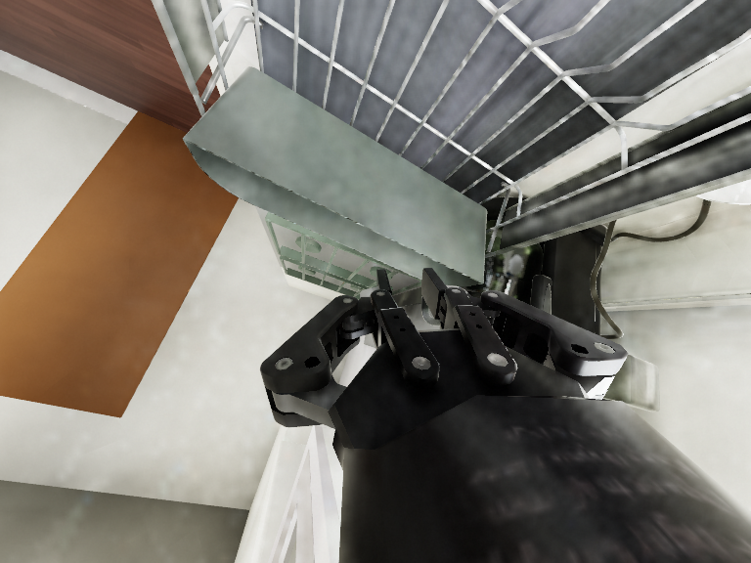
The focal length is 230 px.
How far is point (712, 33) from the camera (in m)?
0.137
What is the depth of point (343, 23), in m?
0.186
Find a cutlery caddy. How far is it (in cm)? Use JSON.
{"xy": [253, 122], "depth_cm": 19.9}
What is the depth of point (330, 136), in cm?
22.6
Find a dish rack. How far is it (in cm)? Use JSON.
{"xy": [629, 174], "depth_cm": 17.4}
